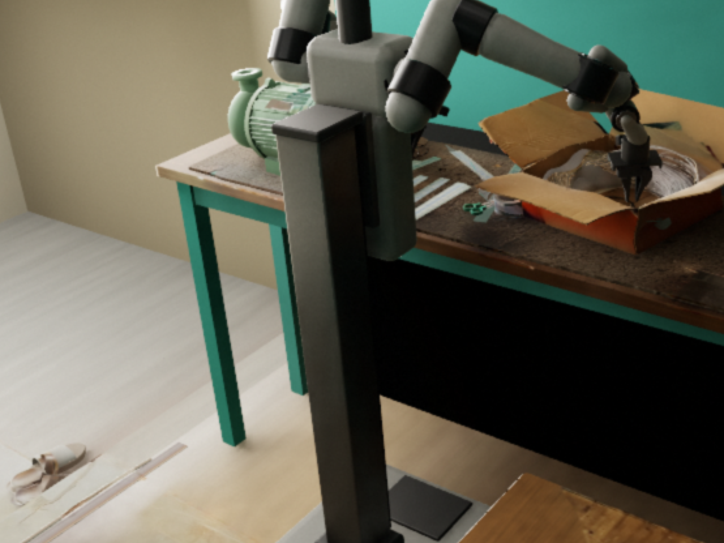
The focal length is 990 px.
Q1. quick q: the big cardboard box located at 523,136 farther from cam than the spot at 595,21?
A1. No

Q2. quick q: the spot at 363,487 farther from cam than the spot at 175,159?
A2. No

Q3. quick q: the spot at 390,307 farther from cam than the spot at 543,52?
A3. Yes

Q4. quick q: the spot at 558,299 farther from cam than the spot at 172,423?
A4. No

